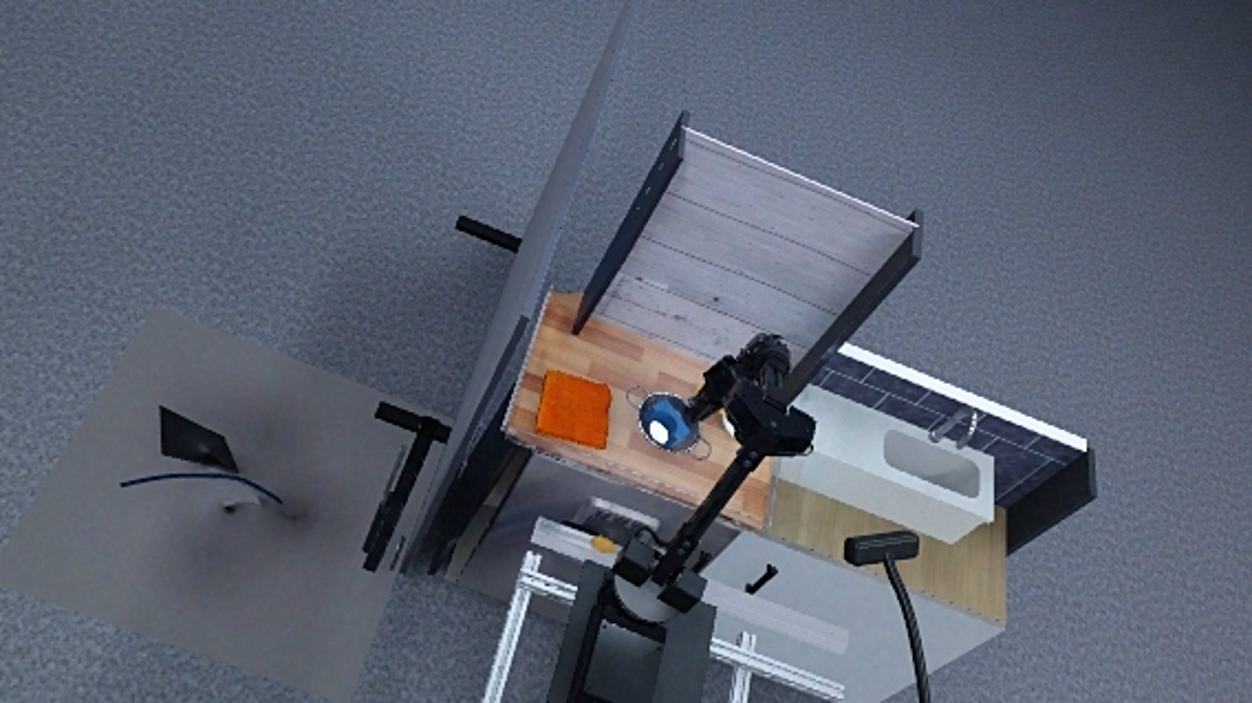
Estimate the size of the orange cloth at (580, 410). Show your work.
True span: about 10.1 cm
Edges: (540, 400), (608, 417)
Apparent span = sqrt((608 - 540)^2 + (417 - 400)^2) = 70 px
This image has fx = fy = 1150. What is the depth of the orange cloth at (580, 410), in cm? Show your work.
Depth = focal length * true span / apparent span = 1150 * 10.1 / 70 = 165.9 cm
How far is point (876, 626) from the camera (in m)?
1.91
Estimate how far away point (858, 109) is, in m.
3.26
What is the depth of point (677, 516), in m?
1.71
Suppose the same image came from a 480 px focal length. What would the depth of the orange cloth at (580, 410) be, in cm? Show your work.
Depth = focal length * true span / apparent span = 480 * 10.1 / 70 = 69.3 cm
